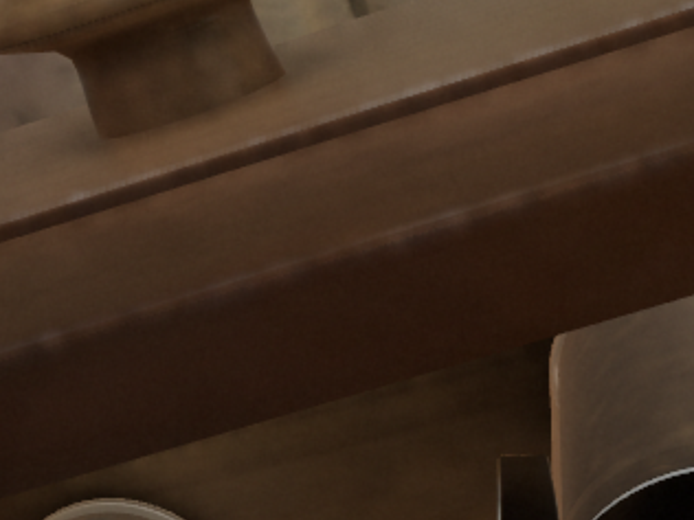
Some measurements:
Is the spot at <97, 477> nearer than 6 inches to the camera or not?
No.
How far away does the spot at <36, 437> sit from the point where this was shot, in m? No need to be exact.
Approximately 0.09 meters.
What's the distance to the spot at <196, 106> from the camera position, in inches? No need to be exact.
Approximately 6 inches.
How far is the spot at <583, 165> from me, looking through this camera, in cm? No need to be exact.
Approximately 8 centimeters.
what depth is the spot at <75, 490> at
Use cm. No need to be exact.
Approximately 23 centimeters.
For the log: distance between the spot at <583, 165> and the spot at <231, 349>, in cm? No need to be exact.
Approximately 3 centimeters.
